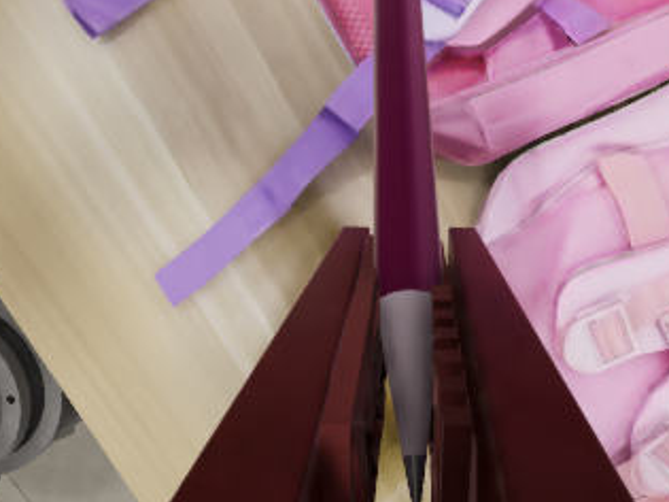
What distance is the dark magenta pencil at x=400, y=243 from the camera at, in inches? 2.3
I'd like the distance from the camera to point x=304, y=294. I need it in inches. 2.1
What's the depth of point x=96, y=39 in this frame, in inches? 13.9
